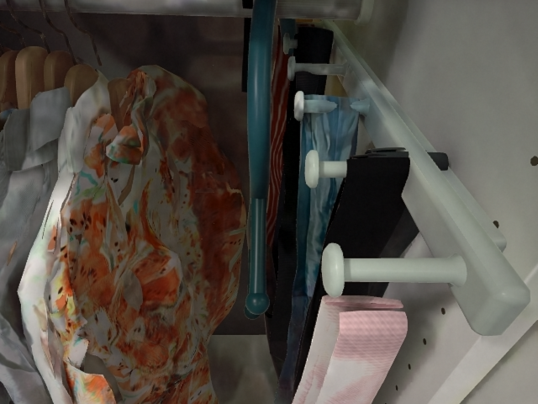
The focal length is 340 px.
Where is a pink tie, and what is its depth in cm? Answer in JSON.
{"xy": [361, 334], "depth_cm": 13.8}
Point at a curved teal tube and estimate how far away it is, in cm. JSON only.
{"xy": [261, 143], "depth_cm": 27.5}
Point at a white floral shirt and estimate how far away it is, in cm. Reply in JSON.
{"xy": [48, 348], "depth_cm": 31.2}
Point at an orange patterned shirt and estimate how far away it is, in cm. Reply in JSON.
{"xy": [105, 323], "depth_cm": 37.1}
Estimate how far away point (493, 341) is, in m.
0.15
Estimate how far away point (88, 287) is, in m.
0.34
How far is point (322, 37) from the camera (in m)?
0.35
